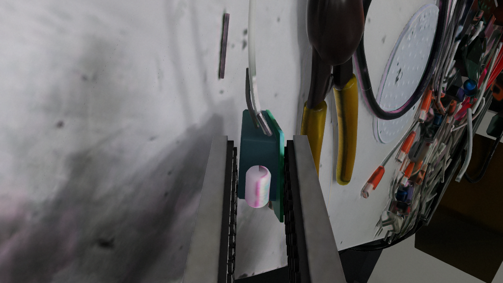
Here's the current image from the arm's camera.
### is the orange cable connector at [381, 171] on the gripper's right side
yes

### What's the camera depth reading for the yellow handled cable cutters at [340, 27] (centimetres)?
16.7 cm

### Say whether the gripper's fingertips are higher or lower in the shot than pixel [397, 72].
lower

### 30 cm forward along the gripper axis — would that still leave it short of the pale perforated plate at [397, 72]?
no

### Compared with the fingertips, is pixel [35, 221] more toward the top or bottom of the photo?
bottom

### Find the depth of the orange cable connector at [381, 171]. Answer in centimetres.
34.0 cm

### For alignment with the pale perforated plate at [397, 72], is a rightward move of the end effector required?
yes

